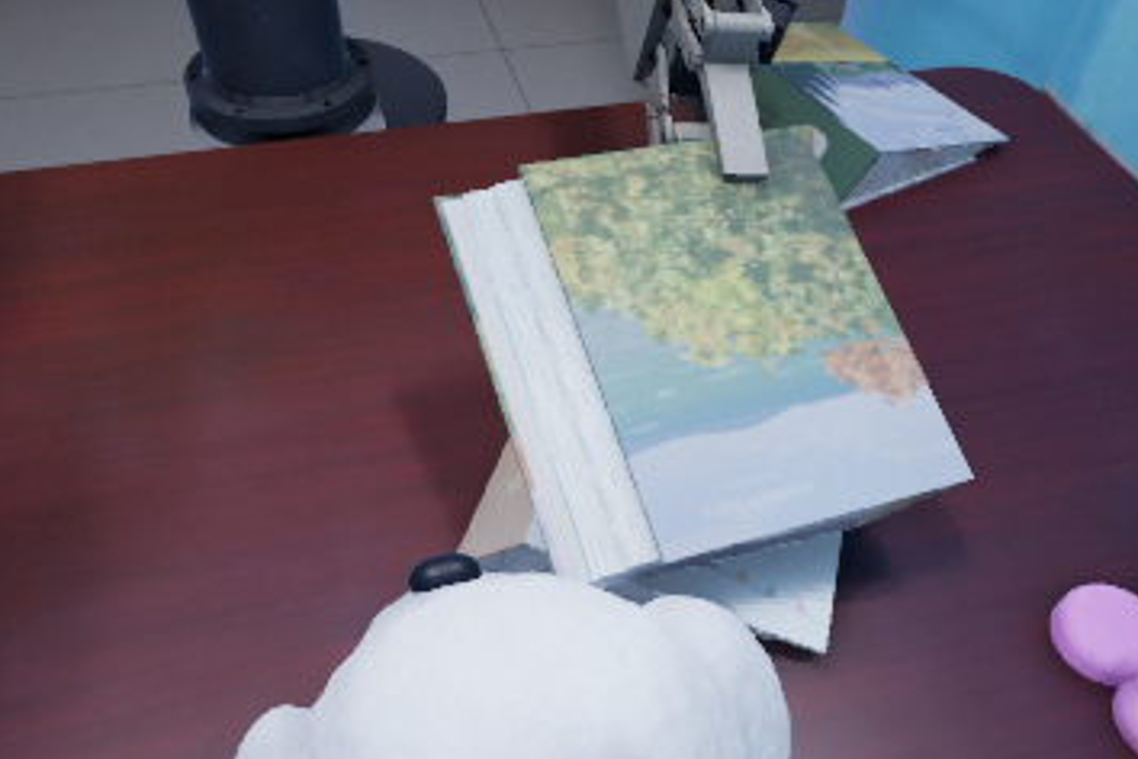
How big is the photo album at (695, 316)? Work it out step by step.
True size ~ 18.4 cm
Edges: (640, 148), (771, 549)
Apparent size = sqrt((771 - 640)**2 + (549 - 148)**2) = 422 px
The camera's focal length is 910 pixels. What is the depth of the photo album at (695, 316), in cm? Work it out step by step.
Distance from the camera = focal length * true size / apparent size = 910 * 18.4 / 422 = 39.7 cm
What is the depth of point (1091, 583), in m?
0.42
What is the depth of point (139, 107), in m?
1.95
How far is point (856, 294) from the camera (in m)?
0.39
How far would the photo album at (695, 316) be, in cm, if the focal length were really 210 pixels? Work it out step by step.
Distance from the camera = focal length * true size / apparent size = 210 * 18.4 / 422 = 9.2 cm
